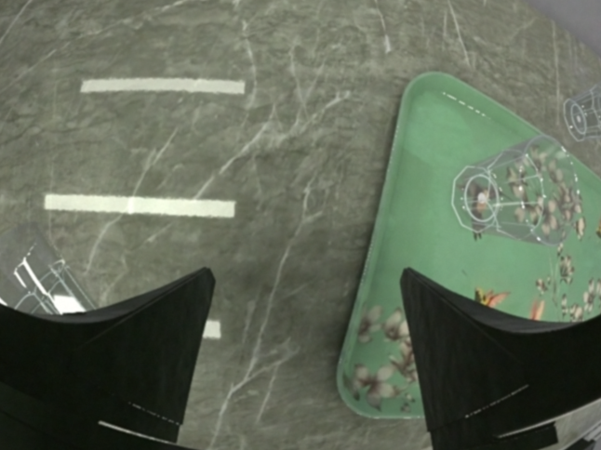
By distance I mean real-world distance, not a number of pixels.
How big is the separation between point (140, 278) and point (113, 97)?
0.143 meters

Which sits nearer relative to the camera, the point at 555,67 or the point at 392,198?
the point at 392,198

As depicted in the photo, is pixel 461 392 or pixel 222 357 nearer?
pixel 461 392

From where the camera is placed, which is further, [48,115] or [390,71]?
[390,71]

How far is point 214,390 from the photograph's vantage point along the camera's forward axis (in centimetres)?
22.9

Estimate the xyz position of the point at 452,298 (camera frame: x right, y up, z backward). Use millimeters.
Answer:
(46, -23, -90)

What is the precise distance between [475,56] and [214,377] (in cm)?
40.2

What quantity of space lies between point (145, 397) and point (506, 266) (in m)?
0.324

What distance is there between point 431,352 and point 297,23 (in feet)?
0.880

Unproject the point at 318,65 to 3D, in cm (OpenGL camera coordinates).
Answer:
(1.4, 13.3, -24.9)

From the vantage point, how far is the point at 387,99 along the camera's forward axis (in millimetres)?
261

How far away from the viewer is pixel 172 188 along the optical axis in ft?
0.741

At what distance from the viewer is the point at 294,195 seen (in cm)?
24.4

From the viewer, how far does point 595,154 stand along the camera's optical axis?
335mm

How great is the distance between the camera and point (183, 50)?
0.227 m

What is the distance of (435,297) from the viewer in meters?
0.097

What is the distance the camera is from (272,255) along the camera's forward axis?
0.788ft
